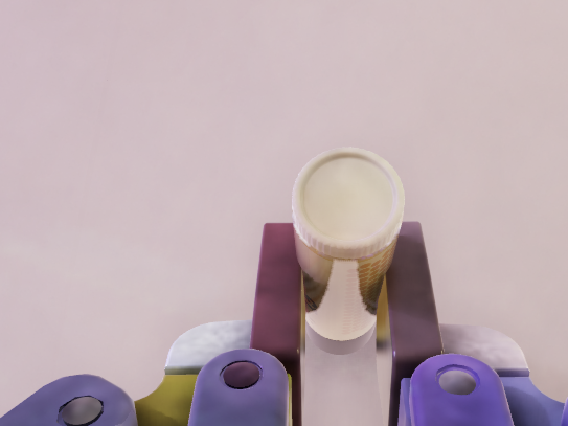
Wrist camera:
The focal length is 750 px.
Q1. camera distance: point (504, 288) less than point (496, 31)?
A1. Yes.

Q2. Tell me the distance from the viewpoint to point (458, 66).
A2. 203mm.

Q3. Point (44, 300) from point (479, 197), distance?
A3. 111mm.

